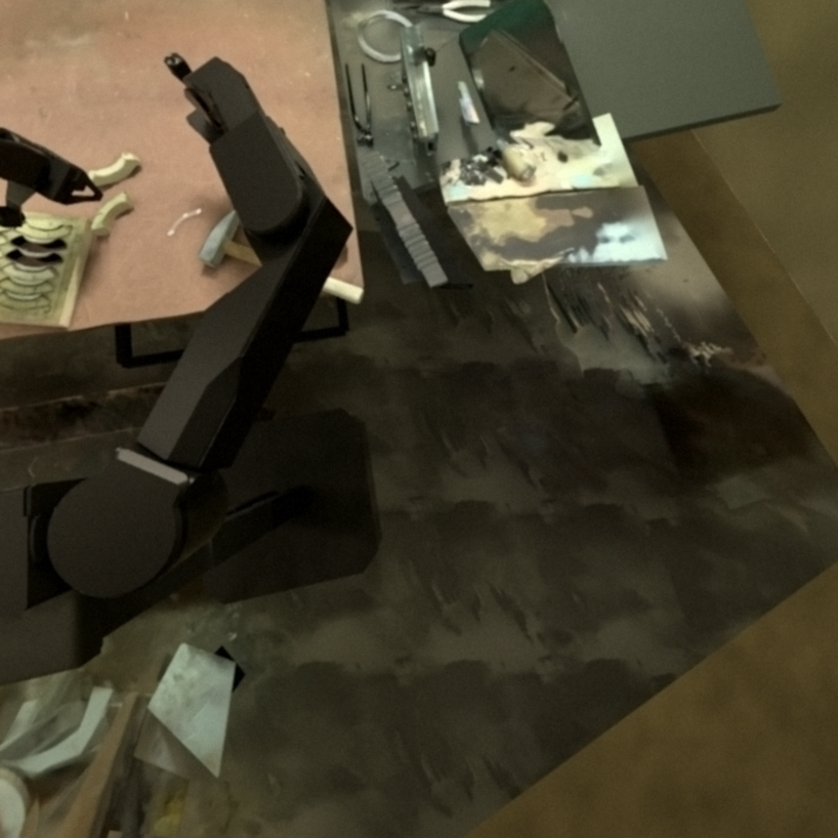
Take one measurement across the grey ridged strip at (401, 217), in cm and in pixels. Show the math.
Actual span ~ 30.5 cm
Edge pixels: (375, 151), (431, 289)
Apparent span = sqrt((431 - 375)**2 + (289 - 151)**2) = 149 px
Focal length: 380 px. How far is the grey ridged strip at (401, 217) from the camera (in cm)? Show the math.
Distance from the camera = focal length * actual span / apparent span = 380 * 30.5 / 149 = 77.8 cm
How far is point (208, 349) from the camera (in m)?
0.41
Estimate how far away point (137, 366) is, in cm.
142.1
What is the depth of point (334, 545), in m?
1.40
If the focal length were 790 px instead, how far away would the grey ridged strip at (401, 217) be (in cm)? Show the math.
Distance from the camera = focal length * actual span / apparent span = 790 * 30.5 / 149 = 161.7 cm
